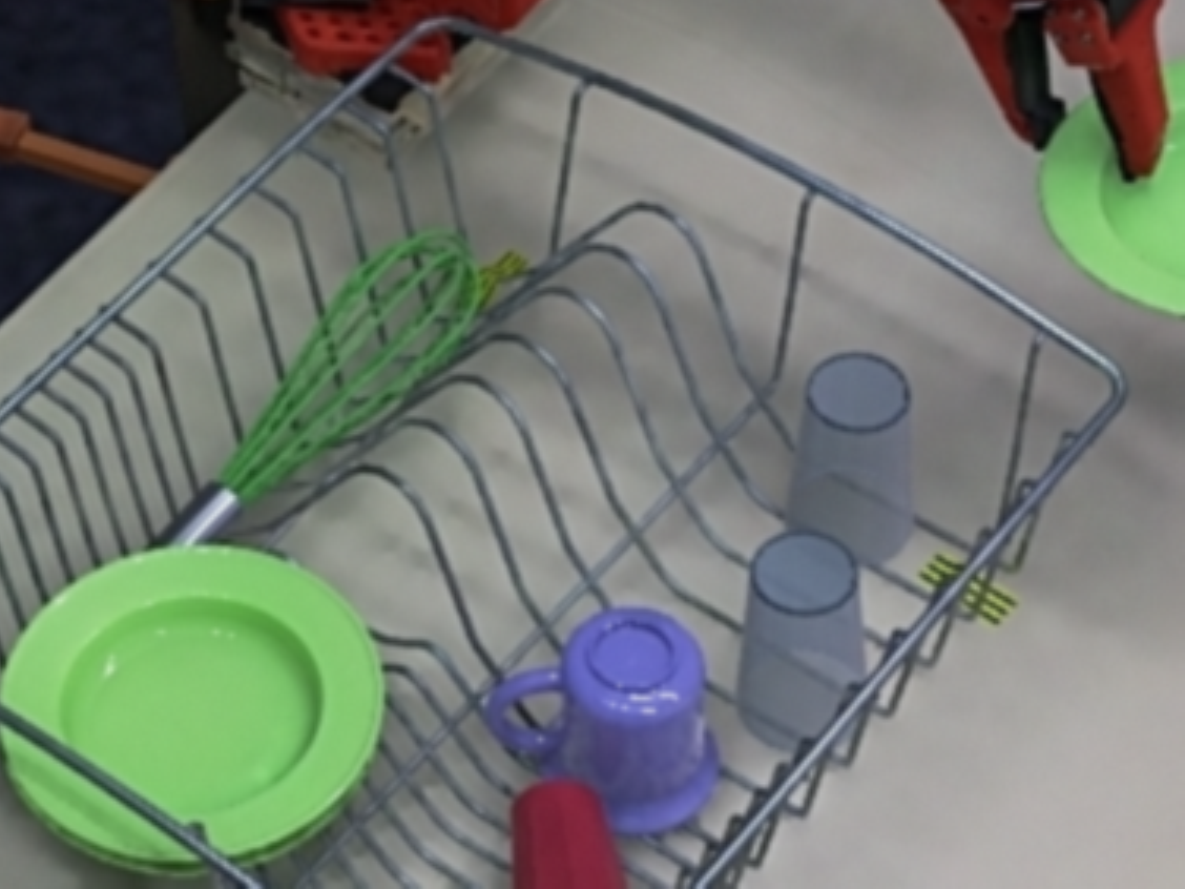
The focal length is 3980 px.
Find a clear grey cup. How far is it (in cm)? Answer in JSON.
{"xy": [874, 408], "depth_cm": 135.4}
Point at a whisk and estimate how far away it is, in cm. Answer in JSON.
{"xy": [212, 515], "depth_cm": 138.8}
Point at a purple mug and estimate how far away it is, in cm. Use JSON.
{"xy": [669, 764], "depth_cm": 130.4}
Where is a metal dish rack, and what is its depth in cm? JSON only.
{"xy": [814, 748], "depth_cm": 123.0}
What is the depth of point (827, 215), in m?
1.515
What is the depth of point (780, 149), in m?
1.541
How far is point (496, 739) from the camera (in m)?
1.323
